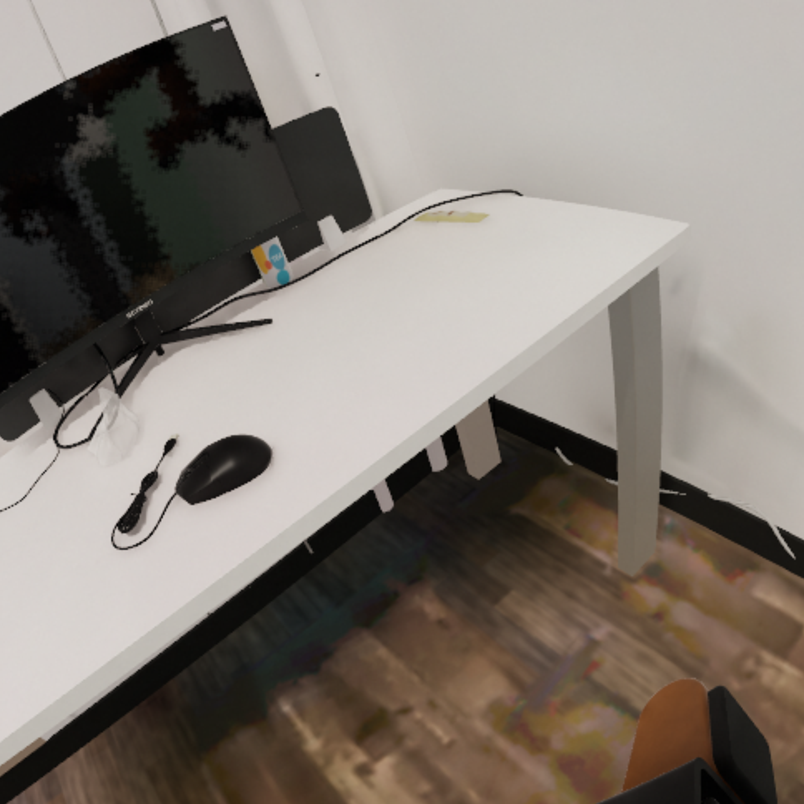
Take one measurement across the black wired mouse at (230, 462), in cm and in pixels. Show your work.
Actual size ≈ 11.4 cm
Edges: (174, 488), (268, 445)
Apparent size = √((268 - 174)² + (488 - 445)²) = 103 px
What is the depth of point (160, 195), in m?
0.766
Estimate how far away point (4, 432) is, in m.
0.864
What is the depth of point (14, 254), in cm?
68.4
